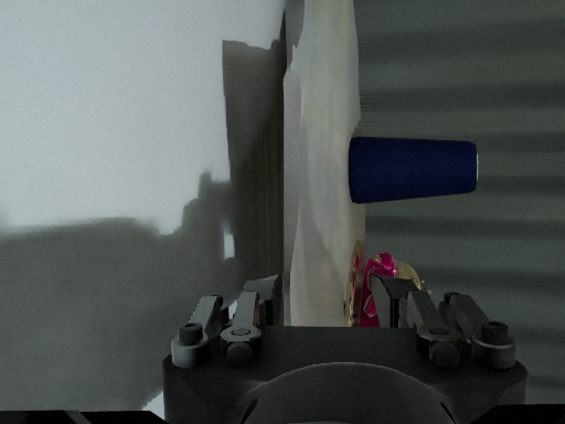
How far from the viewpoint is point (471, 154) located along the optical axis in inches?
15.40

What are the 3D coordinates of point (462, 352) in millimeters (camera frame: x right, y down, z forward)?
(48, 38, 130)

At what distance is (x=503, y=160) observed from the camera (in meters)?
1.507

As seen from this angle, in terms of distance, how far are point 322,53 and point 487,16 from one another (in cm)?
127.0

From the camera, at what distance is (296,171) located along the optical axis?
0.192 m

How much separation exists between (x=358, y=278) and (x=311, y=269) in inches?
3.13

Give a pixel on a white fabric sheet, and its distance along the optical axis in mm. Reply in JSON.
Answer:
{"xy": [333, 95], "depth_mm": 399}

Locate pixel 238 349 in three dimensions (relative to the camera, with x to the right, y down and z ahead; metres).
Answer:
(-0.011, 0.034, 0.120)

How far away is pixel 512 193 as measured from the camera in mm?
1526

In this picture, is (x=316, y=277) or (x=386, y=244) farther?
(x=386, y=244)

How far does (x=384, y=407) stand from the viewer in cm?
8.1

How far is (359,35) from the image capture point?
1.537 metres

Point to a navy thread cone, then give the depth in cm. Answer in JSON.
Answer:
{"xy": [388, 179], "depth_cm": 40.4}

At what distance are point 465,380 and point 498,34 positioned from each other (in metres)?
1.559

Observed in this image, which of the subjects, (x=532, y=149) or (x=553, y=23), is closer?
(x=553, y=23)

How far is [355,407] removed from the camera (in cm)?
8.1

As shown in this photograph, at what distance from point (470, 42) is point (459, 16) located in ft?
0.280

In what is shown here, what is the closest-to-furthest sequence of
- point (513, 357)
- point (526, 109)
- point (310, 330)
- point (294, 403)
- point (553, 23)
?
point (294, 403) < point (513, 357) < point (310, 330) < point (553, 23) < point (526, 109)

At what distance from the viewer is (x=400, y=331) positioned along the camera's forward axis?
14.4 cm
